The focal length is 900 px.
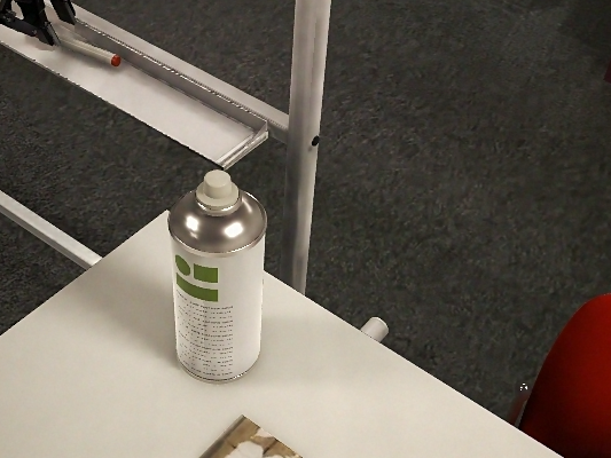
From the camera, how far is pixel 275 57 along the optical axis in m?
2.26

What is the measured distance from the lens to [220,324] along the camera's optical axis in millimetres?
629

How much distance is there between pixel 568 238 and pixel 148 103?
112.0 centimetres

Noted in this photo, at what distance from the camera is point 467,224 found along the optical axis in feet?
6.15

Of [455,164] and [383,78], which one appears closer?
[455,164]

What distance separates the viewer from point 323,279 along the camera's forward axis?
1741mm

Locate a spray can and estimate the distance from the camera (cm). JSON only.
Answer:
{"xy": [225, 339], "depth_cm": 64.1}

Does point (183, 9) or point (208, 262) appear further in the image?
point (183, 9)

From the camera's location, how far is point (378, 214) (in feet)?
6.17

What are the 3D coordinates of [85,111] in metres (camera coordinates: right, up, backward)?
(-0.501, 0.268, -2.059)

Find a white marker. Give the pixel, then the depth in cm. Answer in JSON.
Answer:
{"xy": [99, 54], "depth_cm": 106.2}

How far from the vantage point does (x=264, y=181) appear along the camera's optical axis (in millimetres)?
1930

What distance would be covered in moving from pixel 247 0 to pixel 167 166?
0.70m

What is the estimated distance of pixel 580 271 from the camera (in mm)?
1799

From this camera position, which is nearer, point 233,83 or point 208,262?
point 208,262

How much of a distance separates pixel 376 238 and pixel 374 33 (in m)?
0.75

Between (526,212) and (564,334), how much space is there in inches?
46.73

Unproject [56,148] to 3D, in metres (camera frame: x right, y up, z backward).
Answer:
(-0.540, 0.176, -1.963)

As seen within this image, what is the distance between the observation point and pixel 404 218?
73.88 inches
